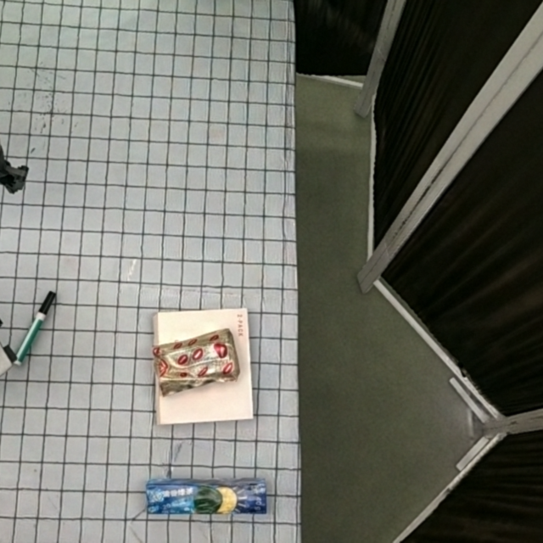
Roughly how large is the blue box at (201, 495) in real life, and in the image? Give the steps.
Physical size ≈ 20.6 cm
Edge pixels: (146, 495), (266, 495)
Apparent size = 266 − 146 = 120 px
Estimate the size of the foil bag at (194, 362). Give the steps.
Physical size ≈ 14.7 cm
Edge pixels: (155, 372), (236, 353)
Apparent size = √((236 − 155)² + (372 − 353)²) = 83 px
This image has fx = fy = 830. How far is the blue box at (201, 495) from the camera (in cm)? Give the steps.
Distance from the camera = focal length × physical size / apparent size = 830 × 20.6 / 120 = 142.5 cm
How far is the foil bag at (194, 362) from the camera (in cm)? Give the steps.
Distance from the camera = focal length × physical size / apparent size = 830 × 14.7 / 83 = 147.0 cm
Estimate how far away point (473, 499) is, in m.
1.79
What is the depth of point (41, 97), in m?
1.64
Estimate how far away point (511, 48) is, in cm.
108.1
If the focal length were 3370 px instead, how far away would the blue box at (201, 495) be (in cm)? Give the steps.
Distance from the camera = focal length × physical size / apparent size = 3370 × 20.6 / 120 = 578.5 cm
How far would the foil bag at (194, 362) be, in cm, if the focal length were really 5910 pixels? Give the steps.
Distance from the camera = focal length × physical size / apparent size = 5910 × 14.7 / 83 = 1046.7 cm
